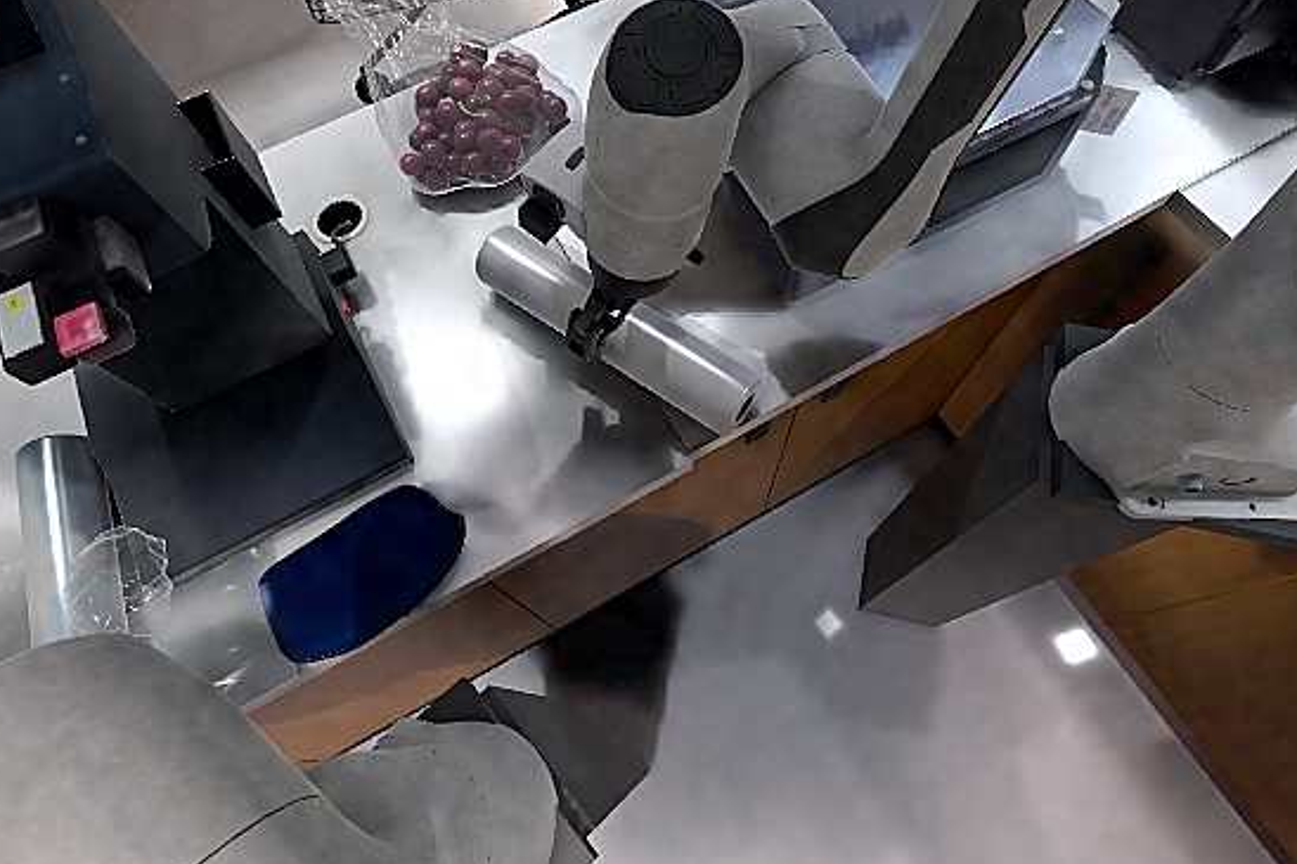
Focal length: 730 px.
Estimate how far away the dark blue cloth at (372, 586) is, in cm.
65.4
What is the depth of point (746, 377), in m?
0.64
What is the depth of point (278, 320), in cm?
64.3
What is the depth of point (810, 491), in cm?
148.3
